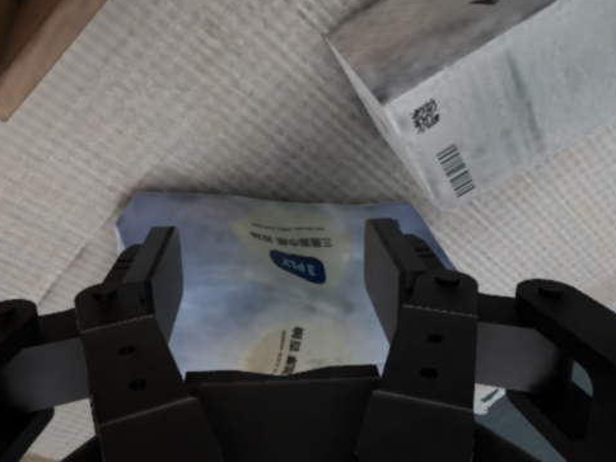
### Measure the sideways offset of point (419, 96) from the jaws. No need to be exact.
Right 7 cm

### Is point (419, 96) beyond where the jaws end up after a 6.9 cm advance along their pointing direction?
Yes

